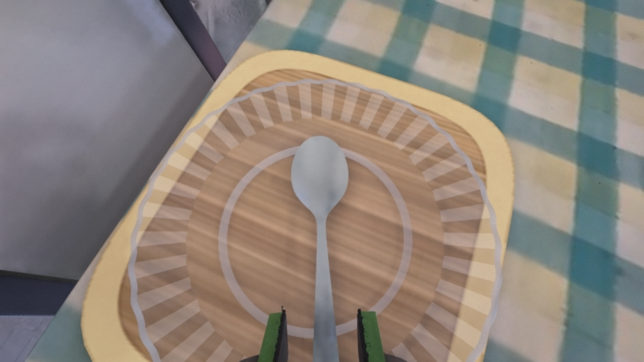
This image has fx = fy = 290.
Q: How far forward of the tool tip is the surface at column 37, row 140, along the tool axis, in mm?
A: roughly 83mm
Q: How far forward of the tool tip is the surface at column 109, row 190, along the tool axis, in mm?
A: roughly 136mm
Q: How far forward of the tool tip is the surface at column 2, row 7, along the tool axis, in mm?
A: roughly 64mm
Q: lateral offset of the surface at column 2, row 7 from the gripper fingers, in mm?
A: left: 199mm
Q: how much do we shift the wrist sideways to center the fingers on the surface at column 37, row 140
Give it in mm.
A: left: 211mm
Q: The surface at column 109, row 190 - right of the hand or not?
A: no
